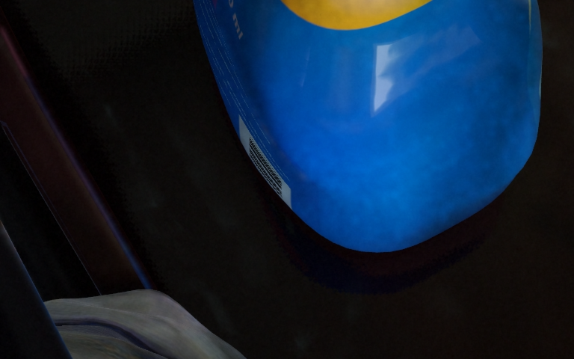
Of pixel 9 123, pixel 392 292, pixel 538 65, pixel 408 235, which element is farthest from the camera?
pixel 392 292

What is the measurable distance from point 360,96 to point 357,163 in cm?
2.3

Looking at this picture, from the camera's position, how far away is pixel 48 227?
1.649 ft

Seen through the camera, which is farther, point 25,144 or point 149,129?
point 149,129

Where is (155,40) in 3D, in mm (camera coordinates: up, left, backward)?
(43, 41, -658)

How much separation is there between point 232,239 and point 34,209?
0.150 metres

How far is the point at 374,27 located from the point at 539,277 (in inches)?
6.58

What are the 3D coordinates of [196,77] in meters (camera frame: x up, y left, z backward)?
(0.031, 0.028, -0.656)

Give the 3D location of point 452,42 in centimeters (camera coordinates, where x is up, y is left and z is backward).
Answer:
(3.3, -4.0, -51.1)

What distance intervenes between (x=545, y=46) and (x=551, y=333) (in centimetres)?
8.8

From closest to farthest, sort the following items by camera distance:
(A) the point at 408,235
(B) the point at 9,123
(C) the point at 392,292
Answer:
(B) the point at 9,123 → (A) the point at 408,235 → (C) the point at 392,292

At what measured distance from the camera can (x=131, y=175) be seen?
2.135 ft

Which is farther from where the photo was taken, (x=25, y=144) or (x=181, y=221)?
(x=181, y=221)

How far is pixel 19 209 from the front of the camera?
0.502 meters

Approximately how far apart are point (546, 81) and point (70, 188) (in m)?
0.215

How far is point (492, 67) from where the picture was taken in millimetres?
521

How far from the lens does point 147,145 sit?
2.140 feet

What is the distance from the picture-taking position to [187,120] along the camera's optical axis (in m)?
0.653

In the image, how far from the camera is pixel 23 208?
50.2cm

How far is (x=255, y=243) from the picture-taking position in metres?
0.646

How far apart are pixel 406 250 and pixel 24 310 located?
32.8 centimetres

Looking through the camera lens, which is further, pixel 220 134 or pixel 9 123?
pixel 220 134

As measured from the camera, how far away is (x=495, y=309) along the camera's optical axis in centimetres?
64.1
